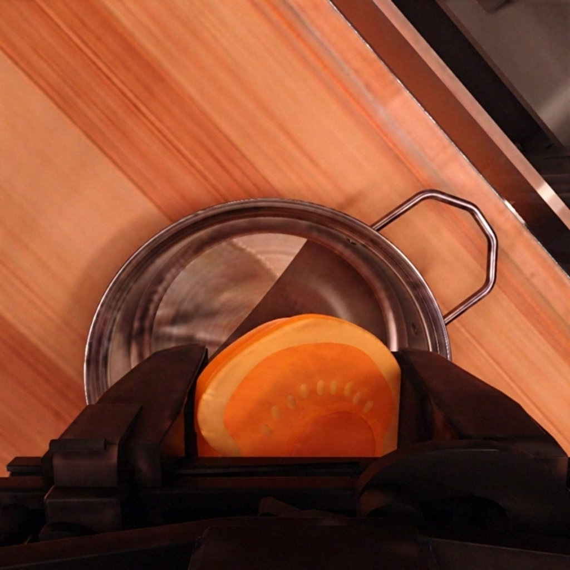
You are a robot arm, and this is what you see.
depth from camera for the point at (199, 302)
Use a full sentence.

Along the camera's viewing axis, the point at (199, 302) is 16.2 cm out.

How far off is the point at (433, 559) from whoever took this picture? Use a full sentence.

In this image, the depth of the point at (433, 559) is roughly 5.8 cm.

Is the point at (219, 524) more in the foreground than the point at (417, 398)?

yes

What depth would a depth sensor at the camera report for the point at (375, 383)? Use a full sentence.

Along the camera's viewing axis, the point at (375, 383) is 10.7 cm out.

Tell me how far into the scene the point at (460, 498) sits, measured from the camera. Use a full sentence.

Measured from the camera, the point at (460, 498) is 7.9 cm away.

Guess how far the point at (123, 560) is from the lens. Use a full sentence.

The estimated depth of the point at (123, 560) from the camera is 6.1 cm.

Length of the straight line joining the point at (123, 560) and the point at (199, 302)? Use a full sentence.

Between the point at (123, 560) and the point at (199, 302), the distance is 10.5 cm.

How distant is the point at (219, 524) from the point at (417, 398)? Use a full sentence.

The point at (417, 398) and the point at (219, 524) are 4.7 cm apart.

